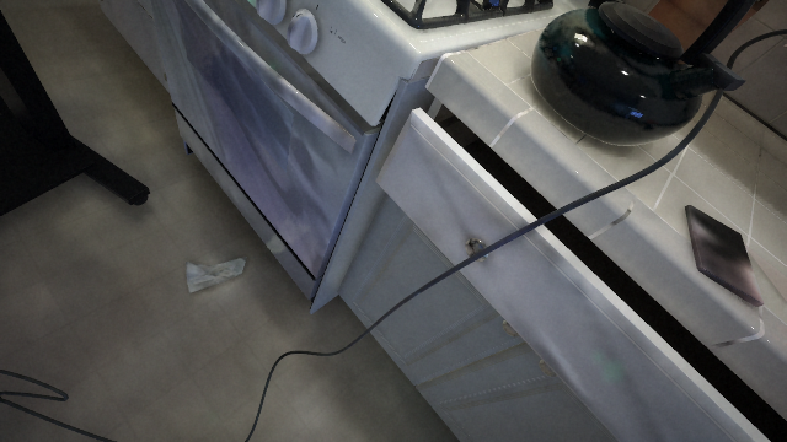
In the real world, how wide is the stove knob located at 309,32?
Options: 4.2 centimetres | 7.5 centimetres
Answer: 4.2 centimetres
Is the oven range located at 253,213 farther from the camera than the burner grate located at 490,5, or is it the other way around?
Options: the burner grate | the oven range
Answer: the oven range
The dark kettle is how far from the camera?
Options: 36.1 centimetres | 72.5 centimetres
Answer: 36.1 centimetres
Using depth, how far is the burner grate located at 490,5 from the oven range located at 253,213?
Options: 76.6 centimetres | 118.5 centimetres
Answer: 76.6 centimetres
